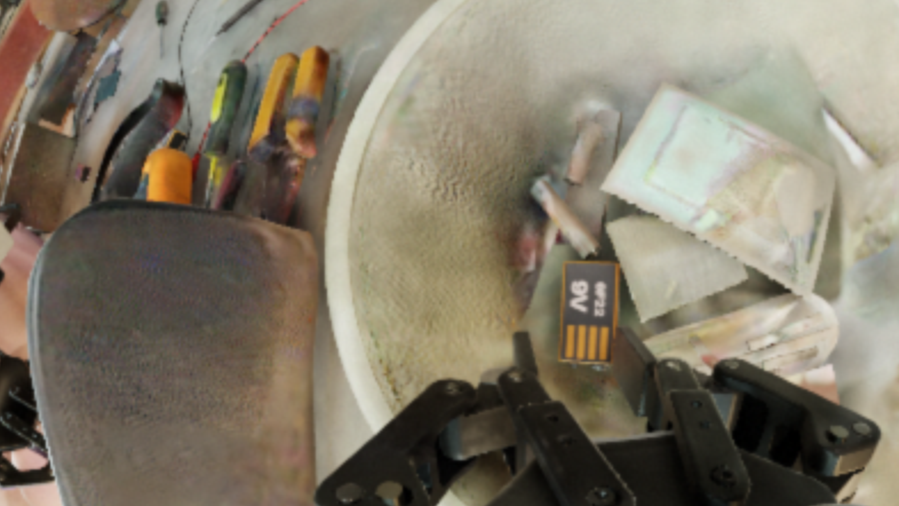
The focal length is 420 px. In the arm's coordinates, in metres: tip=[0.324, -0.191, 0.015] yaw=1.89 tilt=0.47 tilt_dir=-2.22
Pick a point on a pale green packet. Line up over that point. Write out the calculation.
Pale green packet: pixel (680, 182)
Spot straight below the gripper: (574, 347)
Gap right in the image ≈ 0.051 m
Gap up in the image ≈ 0.067 m
Image right, in the arm's axes = (cos(yaw), sin(yaw)) = (cos(1.89), sin(1.89)) = (-0.314, 0.949)
Image up, in the arm's axes = (-sin(yaw), cos(yaw)) = (-0.949, -0.314)
Move = gap right · image right + gap up · image up = 0.051 · (-0.314, 0.949) + 0.067 · (-0.949, -0.314) = (-0.080, 0.027) m
Goal = tip + move = (0.324, -0.191) + (-0.080, 0.027) = (0.244, -0.164) m
Distance to move = √((-0.080)² + 0.027²) = 0.084 m
Already lined up (within 0.02 m)? 0.084 ≥ 0.02, so no
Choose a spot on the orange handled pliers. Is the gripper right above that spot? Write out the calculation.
Orange handled pliers: pixel (291, 111)
Spot straight below the gripper: (574, 347)
Gap right in the image ≈ -0.178 m
Gap up in the image ≈ 0.154 m
Image right, in the arm's axes = (cos(yaw), sin(yaw)) = (cos(1.89), sin(1.89)) = (-0.314, 0.949)
Image up, in the arm's axes = (-sin(yaw), cos(yaw)) = (-0.949, -0.314)
Move = gap right · image right + gap up · image up = -0.178 · (-0.314, 0.949) + 0.154 · (-0.949, -0.314) = (-0.090, -0.217) m
Goal = tip + move = (0.324, -0.191) + (-0.090, -0.217) = (0.234, -0.408) m
Distance to move = √((-0.090)² + (-0.217)²) = 0.235 m
Lined up (within 0.02 m)? 0.235 ≥ 0.02, so no
